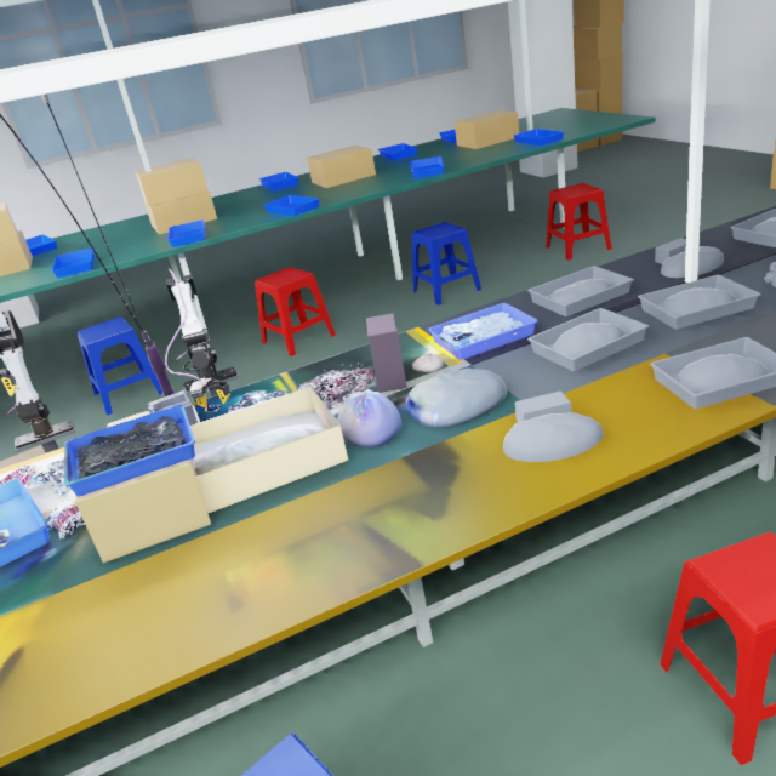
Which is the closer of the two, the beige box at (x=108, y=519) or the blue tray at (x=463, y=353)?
beige box
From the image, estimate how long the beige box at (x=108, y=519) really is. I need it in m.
0.30
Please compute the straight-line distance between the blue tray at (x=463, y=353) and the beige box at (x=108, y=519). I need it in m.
1.34
